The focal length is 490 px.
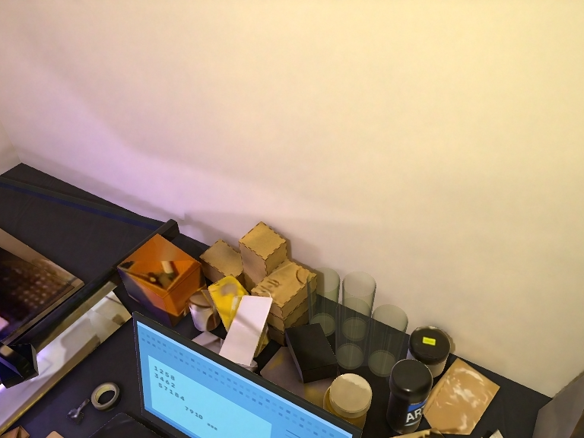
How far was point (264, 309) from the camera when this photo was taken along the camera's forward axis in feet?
2.915

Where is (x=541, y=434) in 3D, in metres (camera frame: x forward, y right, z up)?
(0.711, 0.366, -0.317)

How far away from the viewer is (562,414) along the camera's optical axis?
611 millimetres

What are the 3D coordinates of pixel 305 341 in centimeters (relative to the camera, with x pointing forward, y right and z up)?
(89.4, 2.4, -22.3)

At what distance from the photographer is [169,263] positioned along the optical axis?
3.261 ft

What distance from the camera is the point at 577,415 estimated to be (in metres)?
0.528

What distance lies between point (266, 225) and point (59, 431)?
0.511 m

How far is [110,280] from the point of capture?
0.995 metres

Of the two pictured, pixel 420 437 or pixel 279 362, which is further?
pixel 279 362

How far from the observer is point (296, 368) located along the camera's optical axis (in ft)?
2.967

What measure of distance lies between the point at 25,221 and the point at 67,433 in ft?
2.020

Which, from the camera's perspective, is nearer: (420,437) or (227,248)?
(420,437)

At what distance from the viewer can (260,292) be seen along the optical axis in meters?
0.912

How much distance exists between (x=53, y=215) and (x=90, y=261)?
22.0cm

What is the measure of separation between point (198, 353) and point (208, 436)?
0.168m

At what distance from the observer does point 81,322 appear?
990 mm

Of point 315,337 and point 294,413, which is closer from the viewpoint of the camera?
point 294,413
